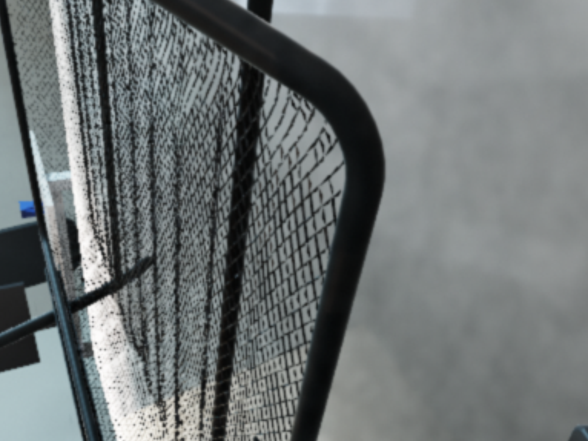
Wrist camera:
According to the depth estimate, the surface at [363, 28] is 14.5 centimetres from the camera.
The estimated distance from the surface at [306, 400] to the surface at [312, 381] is 0.6 centimetres.
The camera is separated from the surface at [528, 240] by 10.6 centimetres.
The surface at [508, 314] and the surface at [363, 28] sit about 8.5 centimetres from each other.
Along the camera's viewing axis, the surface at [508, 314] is 11.4 centimetres out.
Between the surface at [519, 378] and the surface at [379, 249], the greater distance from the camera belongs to the surface at [379, 249].
